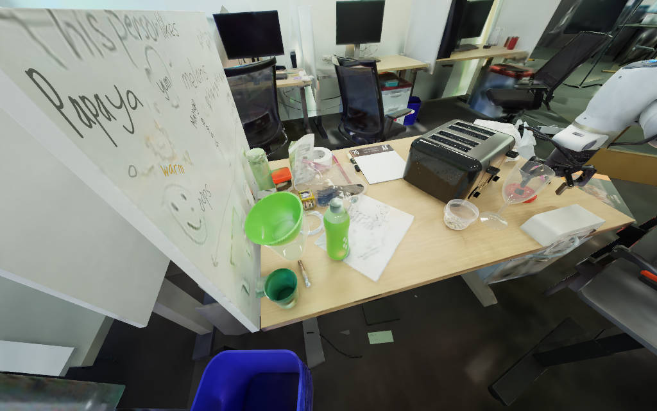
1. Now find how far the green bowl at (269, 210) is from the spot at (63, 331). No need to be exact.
22 inches
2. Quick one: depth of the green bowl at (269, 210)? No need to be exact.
21 inches
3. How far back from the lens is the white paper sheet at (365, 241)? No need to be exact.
25 inches
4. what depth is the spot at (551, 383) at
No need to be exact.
36 inches
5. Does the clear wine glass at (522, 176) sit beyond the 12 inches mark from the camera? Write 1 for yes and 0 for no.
1
